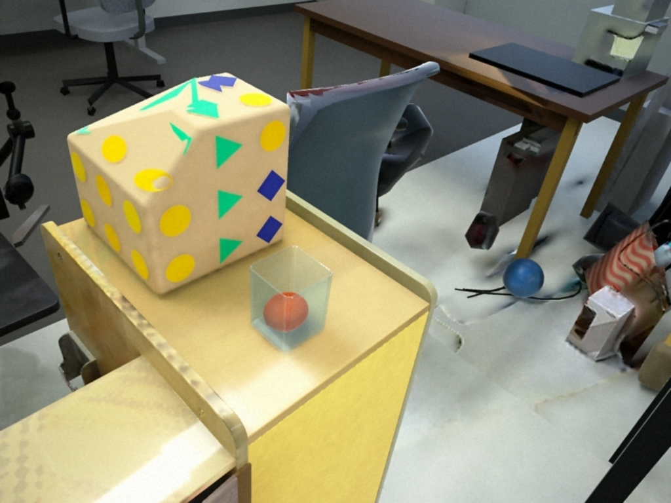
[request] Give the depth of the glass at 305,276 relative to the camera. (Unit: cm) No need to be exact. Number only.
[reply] 54
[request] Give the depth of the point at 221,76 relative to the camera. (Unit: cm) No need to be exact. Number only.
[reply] 60
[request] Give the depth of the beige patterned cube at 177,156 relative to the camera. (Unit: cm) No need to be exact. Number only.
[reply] 49
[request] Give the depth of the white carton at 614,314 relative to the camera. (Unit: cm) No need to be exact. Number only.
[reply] 184
